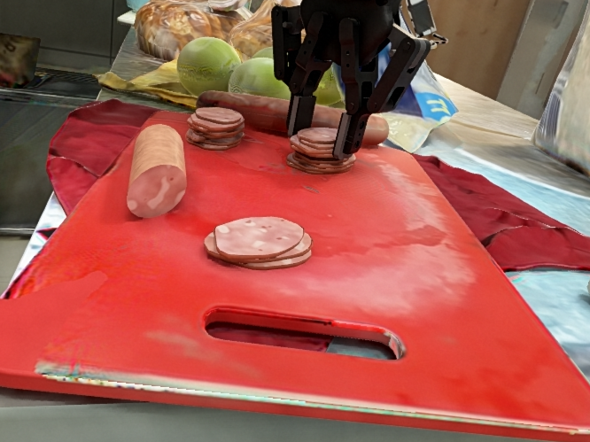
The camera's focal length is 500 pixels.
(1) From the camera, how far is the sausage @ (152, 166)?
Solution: 10.7 in
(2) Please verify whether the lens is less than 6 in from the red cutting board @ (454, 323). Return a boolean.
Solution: false
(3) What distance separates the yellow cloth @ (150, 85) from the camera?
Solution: 22.9 in
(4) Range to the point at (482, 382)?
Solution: 8.6 in
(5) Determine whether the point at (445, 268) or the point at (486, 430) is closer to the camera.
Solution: the point at (486, 430)
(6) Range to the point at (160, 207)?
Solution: 11.4 in
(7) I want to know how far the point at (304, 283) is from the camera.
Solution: 10.2 in
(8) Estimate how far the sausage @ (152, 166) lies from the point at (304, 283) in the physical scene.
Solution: 4.1 in
